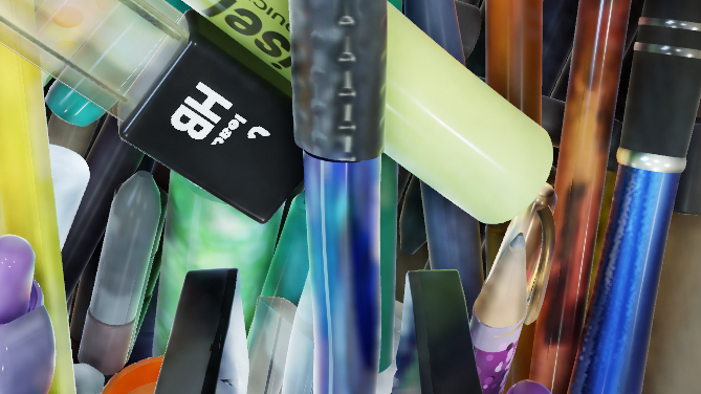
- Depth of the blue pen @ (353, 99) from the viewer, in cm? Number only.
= 9.2
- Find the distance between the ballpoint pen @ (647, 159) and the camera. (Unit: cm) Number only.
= 12.3
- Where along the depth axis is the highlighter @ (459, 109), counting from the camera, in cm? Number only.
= 10.9
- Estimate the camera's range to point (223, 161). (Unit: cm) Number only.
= 11.0
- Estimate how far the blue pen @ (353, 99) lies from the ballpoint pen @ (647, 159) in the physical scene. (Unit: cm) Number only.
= 5.4
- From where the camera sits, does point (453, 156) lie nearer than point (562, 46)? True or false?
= true
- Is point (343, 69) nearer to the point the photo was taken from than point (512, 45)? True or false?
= true
